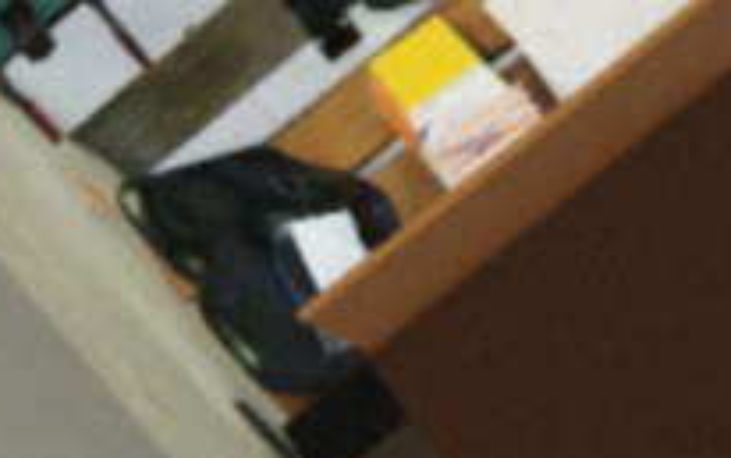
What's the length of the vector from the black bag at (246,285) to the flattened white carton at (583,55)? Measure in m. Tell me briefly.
Estimated: 0.4 m.
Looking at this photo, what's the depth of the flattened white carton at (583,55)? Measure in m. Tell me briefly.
Roughly 1.4 m from the viewpoint.
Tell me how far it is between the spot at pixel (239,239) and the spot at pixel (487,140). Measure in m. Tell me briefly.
Best guess: 0.3 m.
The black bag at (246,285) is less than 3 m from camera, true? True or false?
true
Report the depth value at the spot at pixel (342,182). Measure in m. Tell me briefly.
Estimated at 1.4 m.
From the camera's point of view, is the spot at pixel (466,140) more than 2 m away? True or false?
false
